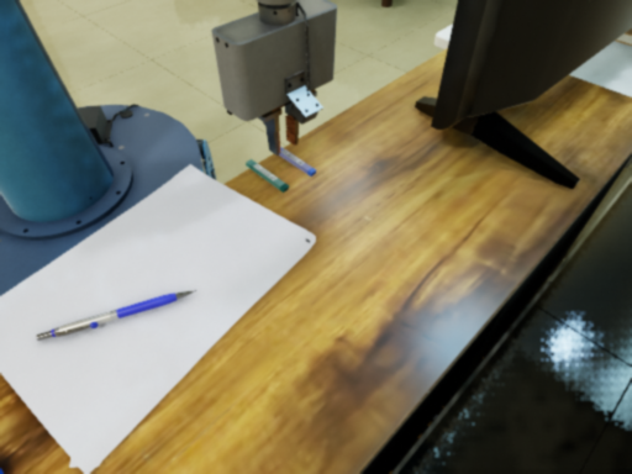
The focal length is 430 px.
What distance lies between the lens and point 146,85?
5.124 ft

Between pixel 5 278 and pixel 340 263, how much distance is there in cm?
56.5

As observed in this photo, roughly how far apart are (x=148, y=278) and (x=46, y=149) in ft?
1.216

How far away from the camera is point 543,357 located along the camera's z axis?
0.855 m

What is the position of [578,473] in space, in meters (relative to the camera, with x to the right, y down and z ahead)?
(0.439, 0.396, 0.721)

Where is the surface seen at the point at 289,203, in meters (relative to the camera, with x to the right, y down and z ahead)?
(-0.032, -0.041, 0.523)

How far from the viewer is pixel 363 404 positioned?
36.5 centimetres

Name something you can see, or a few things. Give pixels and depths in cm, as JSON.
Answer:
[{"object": "green lead refill tube", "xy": [248, 164], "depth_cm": 56.5}, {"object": "black television", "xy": [504, 73], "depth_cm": 50.4}, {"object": "blue lead refill tube", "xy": [305, 166], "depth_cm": 55.9}]

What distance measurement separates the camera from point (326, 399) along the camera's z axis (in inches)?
14.49

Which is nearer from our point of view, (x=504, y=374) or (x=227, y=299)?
(x=227, y=299)

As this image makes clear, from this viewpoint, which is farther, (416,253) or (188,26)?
(188,26)

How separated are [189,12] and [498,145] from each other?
6.129 ft

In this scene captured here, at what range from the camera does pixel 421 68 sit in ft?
2.378

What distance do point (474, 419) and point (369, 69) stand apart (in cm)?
125.9

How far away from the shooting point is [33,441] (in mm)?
351

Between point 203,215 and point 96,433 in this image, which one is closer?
point 96,433

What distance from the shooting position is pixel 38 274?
45.6 cm

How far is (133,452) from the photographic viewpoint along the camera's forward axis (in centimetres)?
34.4
